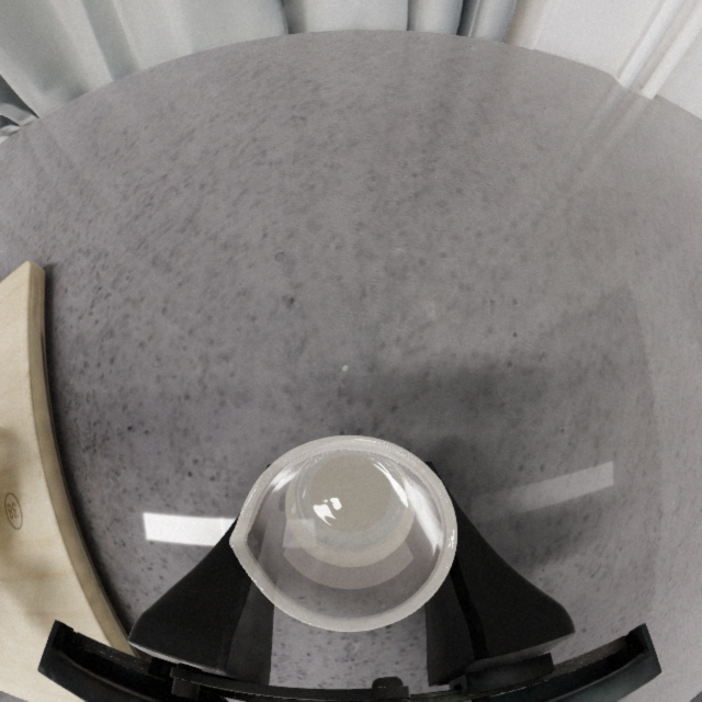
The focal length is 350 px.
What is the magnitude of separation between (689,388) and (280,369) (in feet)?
0.770

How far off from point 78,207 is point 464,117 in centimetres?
26.1

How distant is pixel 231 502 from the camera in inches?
5.06

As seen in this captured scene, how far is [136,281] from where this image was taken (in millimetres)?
153

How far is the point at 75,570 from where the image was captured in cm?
10.1

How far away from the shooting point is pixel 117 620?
0.107 metres

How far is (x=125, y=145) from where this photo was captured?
0.180 m

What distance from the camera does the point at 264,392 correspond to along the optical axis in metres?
0.140

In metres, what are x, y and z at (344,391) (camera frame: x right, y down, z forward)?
(-0.002, 0.016, 0.140)

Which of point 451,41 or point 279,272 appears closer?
point 279,272

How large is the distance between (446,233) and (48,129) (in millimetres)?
383

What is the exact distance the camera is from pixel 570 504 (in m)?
0.126

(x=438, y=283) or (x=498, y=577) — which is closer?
(x=498, y=577)

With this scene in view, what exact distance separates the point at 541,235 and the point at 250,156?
0.546 ft

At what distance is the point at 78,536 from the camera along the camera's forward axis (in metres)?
0.115

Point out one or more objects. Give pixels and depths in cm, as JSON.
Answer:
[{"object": "clear glass beaker", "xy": [339, 512], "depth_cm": 10.5}]

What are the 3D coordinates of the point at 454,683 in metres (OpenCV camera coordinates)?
(0.026, 0.083, 0.055)

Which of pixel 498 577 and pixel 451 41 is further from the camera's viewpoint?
pixel 451 41
